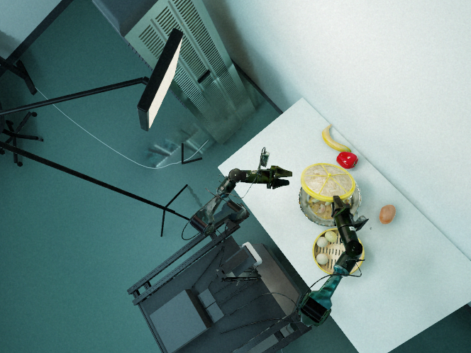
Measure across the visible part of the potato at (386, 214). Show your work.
True span: about 9.2 cm
Endpoints: (382, 223), (391, 204)
Span in pixels = sqrt((391 - 382)^2 + (223 - 204)^2) = 21 px
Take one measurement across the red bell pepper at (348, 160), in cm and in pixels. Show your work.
True span: about 9.4 cm
Endpoints: (337, 155), (355, 164)
Span in pixels = sqrt((355 - 337)^2 + (164 - 155)^2) = 20 px
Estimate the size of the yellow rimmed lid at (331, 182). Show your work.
True span: about 22.3 cm
Endpoints: (300, 182), (355, 182)
Span in pixels = 355 - 300 = 55 px
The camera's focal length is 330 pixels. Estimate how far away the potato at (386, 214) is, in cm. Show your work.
Distance = focal length * true span / span in pixels = 330 * 9.2 / 21 = 144.6 cm
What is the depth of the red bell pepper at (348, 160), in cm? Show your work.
Distance = focal length * true span / span in pixels = 330 * 9.4 / 20 = 155.1 cm
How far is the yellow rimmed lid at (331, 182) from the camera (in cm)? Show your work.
Distance = focal length * true span / span in pixels = 330 * 22.3 / 55 = 133.8 cm
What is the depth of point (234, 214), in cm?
158.7
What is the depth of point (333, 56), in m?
1.140
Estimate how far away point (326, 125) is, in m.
1.697
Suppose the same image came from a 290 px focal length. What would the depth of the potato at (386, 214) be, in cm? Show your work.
Distance = focal length * true span / span in pixels = 290 * 9.2 / 21 = 127.0 cm
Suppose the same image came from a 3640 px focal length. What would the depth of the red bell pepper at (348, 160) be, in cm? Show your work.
Distance = focal length * true span / span in pixels = 3640 * 9.4 / 20 = 1710.8 cm
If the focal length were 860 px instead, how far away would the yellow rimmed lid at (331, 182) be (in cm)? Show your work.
Distance = focal length * true span / span in pixels = 860 * 22.3 / 55 = 348.7 cm
